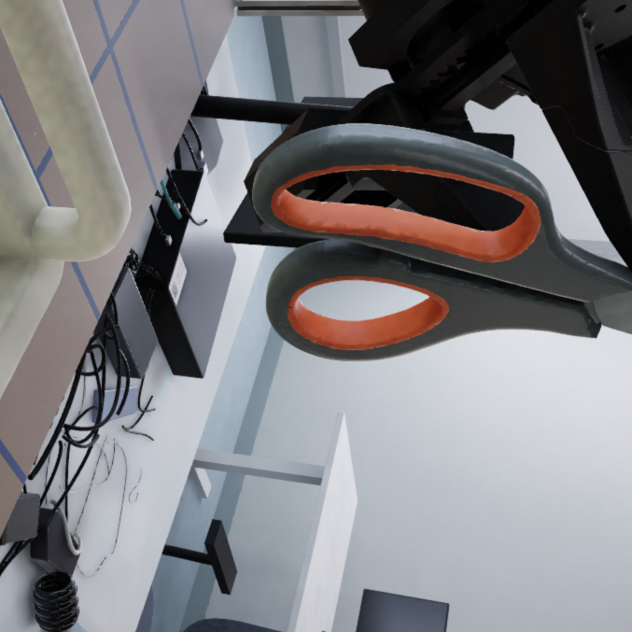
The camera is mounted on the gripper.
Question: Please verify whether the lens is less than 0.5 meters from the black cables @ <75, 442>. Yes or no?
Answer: no

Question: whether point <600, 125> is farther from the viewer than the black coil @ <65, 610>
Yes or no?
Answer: no

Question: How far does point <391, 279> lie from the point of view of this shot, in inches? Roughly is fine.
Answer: Close to 10 inches.

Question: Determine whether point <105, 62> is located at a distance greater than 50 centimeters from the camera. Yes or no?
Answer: yes

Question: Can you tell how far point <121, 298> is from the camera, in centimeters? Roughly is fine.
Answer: Depth: 128 centimeters.

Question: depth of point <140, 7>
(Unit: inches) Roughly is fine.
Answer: Maybe 46 inches.

